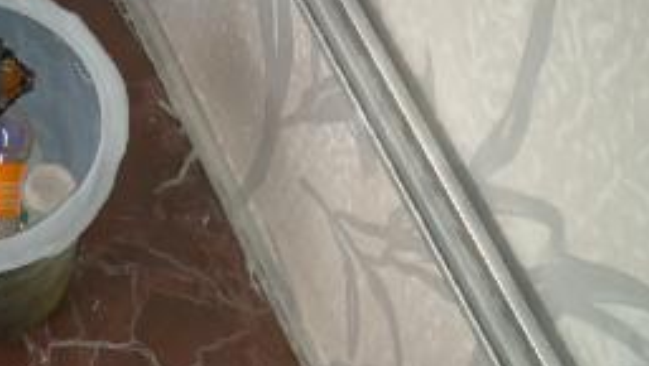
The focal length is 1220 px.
Checking: how far is the surface at (132, 324) from my camera right now? Use millimeters. Reply in plain English. Seen from the camera, the surface at (132, 324) lies at a depth of 1131 mm.
Please estimate how far the surface at (130, 228) lies from the surface at (279, 336). Use millimeters. Reply in plain English. Going straight from the surface at (130, 228) to the surface at (279, 336) covers 180 mm.
Depth to the surface at (122, 210), please. Use millimeters. Reply in plain English. The surface at (122, 210) appears at a camera distance of 1182 mm.
Estimate the distance between the camera and the surface at (125, 316). Use millimeters. Reply in plain English. The range from the camera to the surface at (125, 316) is 1133 mm.
The surface at (130, 228) is how far from the camera? Use millimeters. Reply in plain English. The surface at (130, 228) lies at roughly 1175 mm from the camera.
